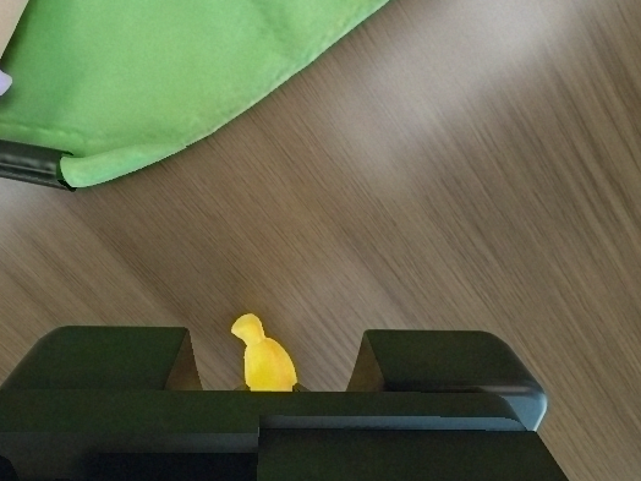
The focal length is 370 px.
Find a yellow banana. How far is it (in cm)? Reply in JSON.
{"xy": [270, 362], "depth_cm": 13.7}
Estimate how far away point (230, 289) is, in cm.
15.4
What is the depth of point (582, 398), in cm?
16.7
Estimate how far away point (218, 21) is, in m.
0.124
